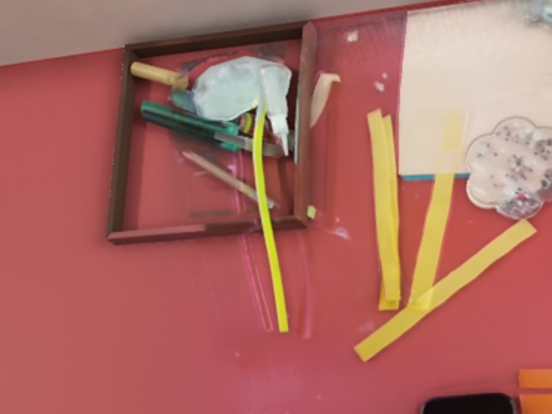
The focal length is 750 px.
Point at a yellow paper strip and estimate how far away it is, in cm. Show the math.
Position in the image: (430, 230)
Edges: (419, 296), (446, 173)
Apparent size = sqrt((446 - 419)^2 + (296 - 173)^2) = 126 px
Actual size ≈ 13.2 cm
Depth = focal length * actual size / apparent size = 750 * 13.2 / 126 = 78.6 cm
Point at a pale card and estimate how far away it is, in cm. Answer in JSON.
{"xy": [472, 71], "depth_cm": 78.7}
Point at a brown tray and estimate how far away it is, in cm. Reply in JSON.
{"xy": [122, 163], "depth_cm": 87.3}
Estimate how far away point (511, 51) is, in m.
0.780
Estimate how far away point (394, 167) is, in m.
0.791
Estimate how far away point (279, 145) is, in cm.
82.9
